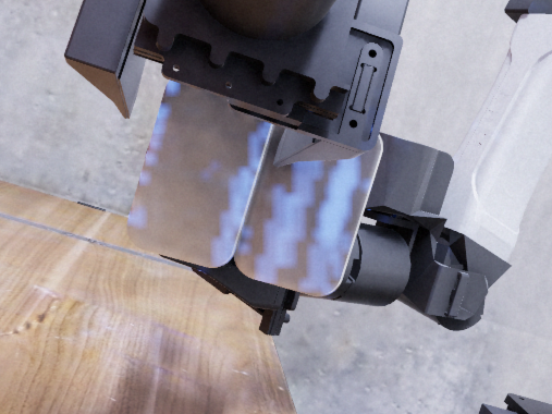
Is point [367, 241] nearer the camera than point [137, 133], or is it the reverse? Return JSON.
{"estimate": "point [367, 241]"}
What is the depth value of point [477, 384]? I need it in m. Return JSON.
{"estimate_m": 1.227}
Estimate the camera's range to point [394, 245]. I need it in m. Return JSON.
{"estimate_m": 0.509}
What distance is point [311, 390] from the camera at? I need it in m. Return JSON.
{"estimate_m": 1.193}
the depth at point [508, 345]? I need it in m. Return JSON.
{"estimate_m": 1.224}
Point [34, 154] is less than 2m from camera, true? Return JSON.
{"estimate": true}
